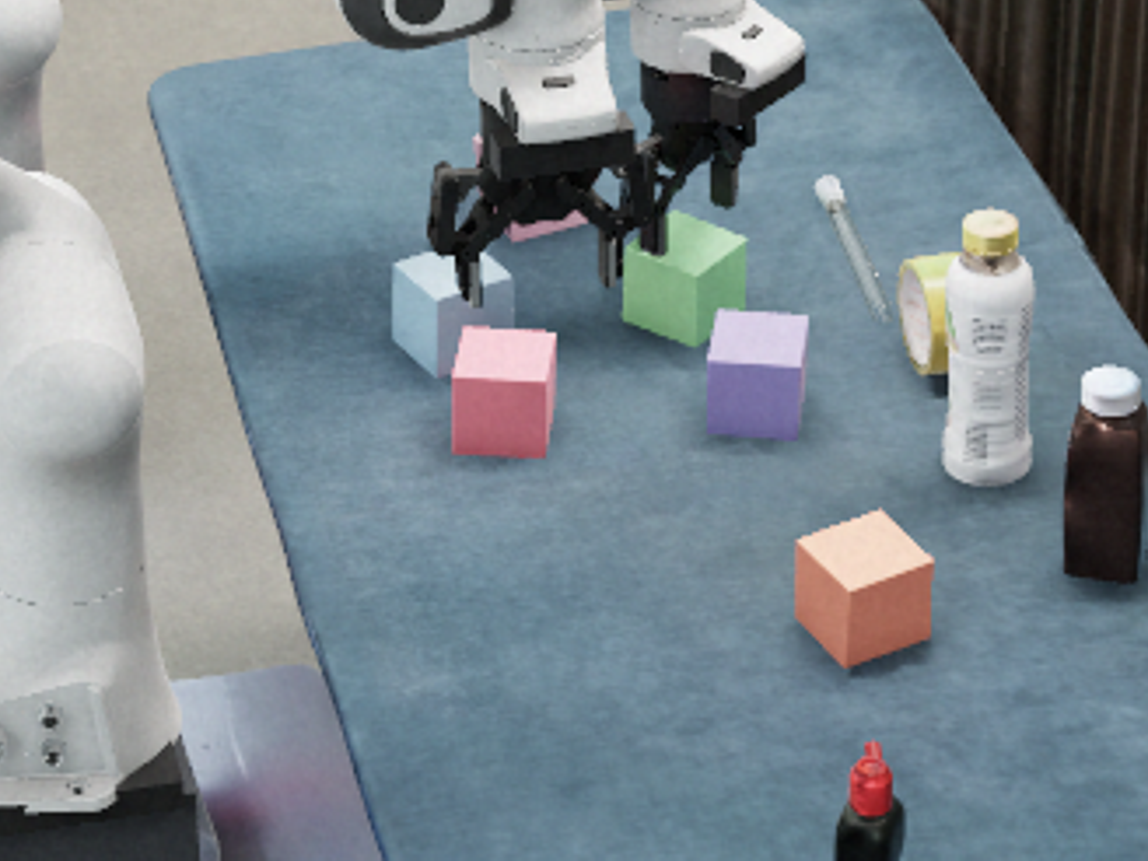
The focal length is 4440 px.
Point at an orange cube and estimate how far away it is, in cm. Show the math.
Position in the image: (866, 593)
Opposite edges: (841, 525), (887, 654)
Size in pixels = √((887 − 841)² + (654 − 525)²) = 137 px
True size ≈ 9.5 cm
Distance = focal length × true size / size in pixels = 4440 × 9.5 / 137 = 307.9 cm
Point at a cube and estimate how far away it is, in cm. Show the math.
Position in the image: (509, 386)
Opposite edges: (504, 329), (504, 454)
Size in pixels = 454 − 329 = 125 px
True size ≈ 9.5 cm
Distance = focal length × true size / size in pixels = 4440 × 9.5 / 125 = 337.4 cm
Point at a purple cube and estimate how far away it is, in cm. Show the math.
Position in the image: (736, 390)
Opposite edges: (751, 437), (761, 311)
Size in pixels = √((761 − 751)² + (437 − 311)²) = 126 px
True size ≈ 9.6 cm
Distance = focal length × true size / size in pixels = 4440 × 9.6 / 126 = 338.3 cm
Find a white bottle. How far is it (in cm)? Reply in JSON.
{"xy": [988, 323], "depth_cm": 321.8}
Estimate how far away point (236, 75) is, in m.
3.879
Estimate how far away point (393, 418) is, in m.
3.396
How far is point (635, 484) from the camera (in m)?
3.307
